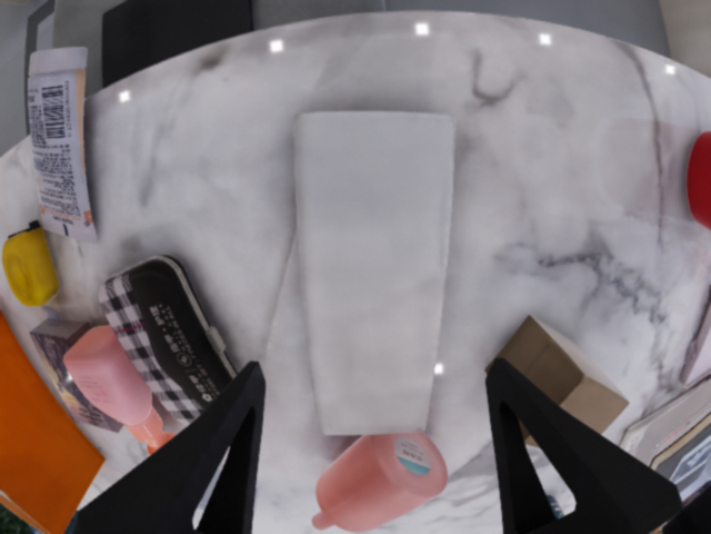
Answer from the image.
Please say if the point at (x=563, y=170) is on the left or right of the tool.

right

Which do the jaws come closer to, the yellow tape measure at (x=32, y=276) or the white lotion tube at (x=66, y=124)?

the white lotion tube

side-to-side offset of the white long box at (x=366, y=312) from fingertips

left 0.4 cm

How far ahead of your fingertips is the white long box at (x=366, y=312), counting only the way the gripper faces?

about 2.5 cm

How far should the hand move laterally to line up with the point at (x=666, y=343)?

right 24.4 cm

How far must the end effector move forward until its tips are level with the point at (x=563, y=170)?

about 6.5 cm

